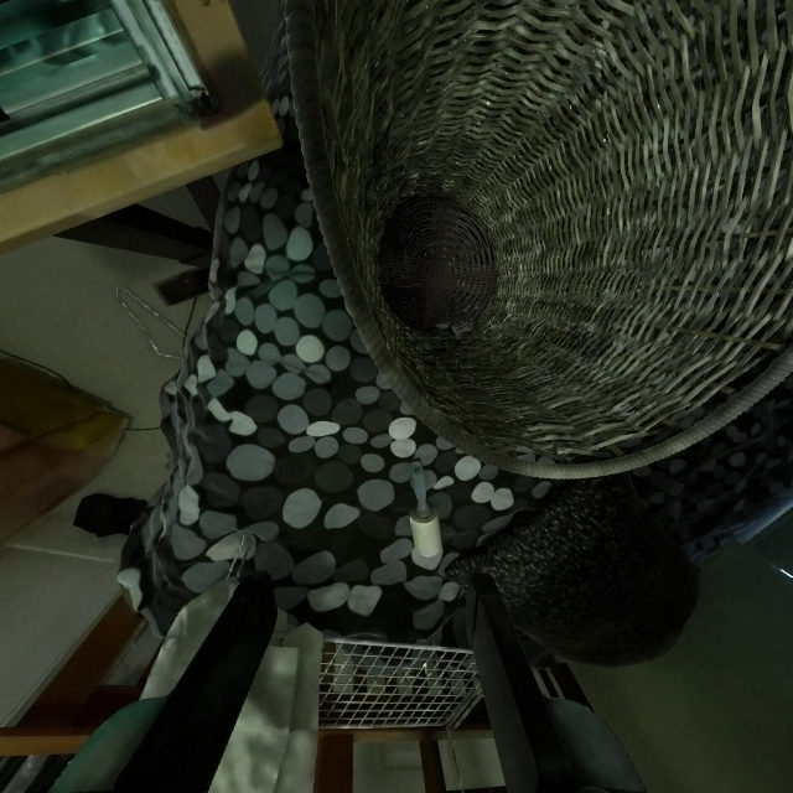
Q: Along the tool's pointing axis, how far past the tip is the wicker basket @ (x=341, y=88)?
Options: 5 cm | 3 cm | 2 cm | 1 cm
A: 5 cm
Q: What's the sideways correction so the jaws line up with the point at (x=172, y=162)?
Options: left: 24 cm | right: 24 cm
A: left: 24 cm
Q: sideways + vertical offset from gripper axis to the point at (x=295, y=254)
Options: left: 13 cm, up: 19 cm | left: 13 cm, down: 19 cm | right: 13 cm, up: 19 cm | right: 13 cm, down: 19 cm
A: left: 13 cm, up: 19 cm
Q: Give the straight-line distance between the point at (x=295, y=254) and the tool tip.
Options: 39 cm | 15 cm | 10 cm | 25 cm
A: 39 cm
